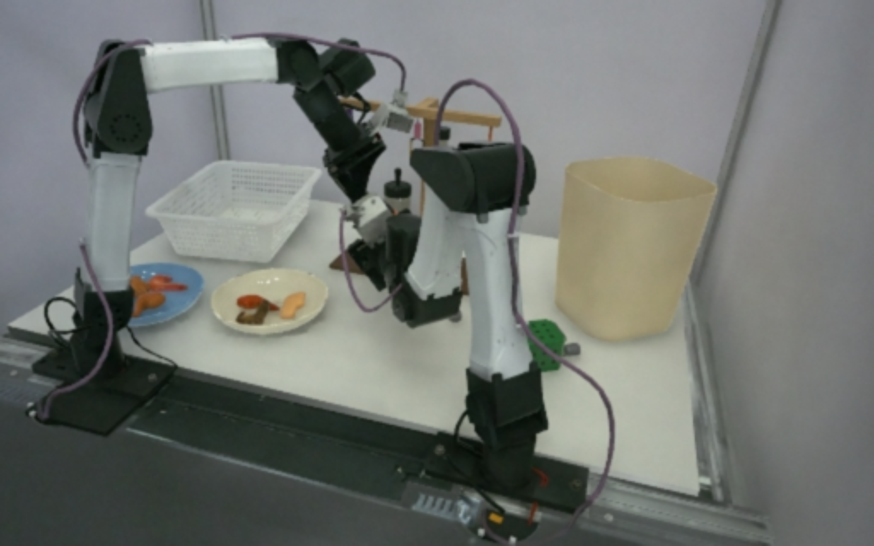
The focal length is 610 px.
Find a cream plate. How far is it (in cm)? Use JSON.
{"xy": [275, 289], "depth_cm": 116.0}
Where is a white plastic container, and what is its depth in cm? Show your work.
Position in the image: (273, 232)
Edge pixels: (153, 203), (305, 216)
Size in the image = sqrt((305 - 153)^2 + (216 - 203)^2) = 153 px
Physical size: about 32.8 cm
Distance from the camera = focal length * physical size / size in the image = 610 * 32.8 / 153 = 130.8 cm
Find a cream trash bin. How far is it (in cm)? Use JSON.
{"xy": [649, 241], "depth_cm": 95.5}
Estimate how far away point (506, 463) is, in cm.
72.8
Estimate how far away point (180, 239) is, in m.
1.24
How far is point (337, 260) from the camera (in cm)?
126.6
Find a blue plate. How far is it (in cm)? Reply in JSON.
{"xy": [188, 275], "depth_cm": 116.3}
